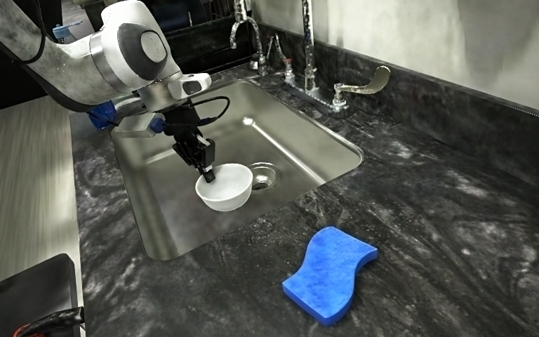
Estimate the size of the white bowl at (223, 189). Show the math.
True span ≈ 11.5 cm
Edge pixels: (195, 187), (251, 187)
Apparent span = 251 - 195 = 56 px
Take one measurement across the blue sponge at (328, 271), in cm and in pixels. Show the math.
True span ≈ 6.8 cm
Edge pixels: (305, 256), (354, 289)
Apparent span = √((354 - 305)² + (289 - 256)²) = 59 px
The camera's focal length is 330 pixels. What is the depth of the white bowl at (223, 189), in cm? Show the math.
Distance = focal length · true span / apparent span = 330 · 11.5 / 56 = 67.8 cm
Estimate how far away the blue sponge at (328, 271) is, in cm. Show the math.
Distance = focal length · true span / apparent span = 330 · 6.8 / 59 = 38.0 cm
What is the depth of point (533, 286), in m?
0.350
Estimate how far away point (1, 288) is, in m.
0.608
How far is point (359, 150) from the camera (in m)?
0.585
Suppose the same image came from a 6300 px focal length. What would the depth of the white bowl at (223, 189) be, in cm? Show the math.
Distance = focal length · true span / apparent span = 6300 · 11.5 / 56 = 1293.8 cm
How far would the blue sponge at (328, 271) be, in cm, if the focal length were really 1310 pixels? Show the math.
Distance = focal length · true span / apparent span = 1310 · 6.8 / 59 = 151.0 cm
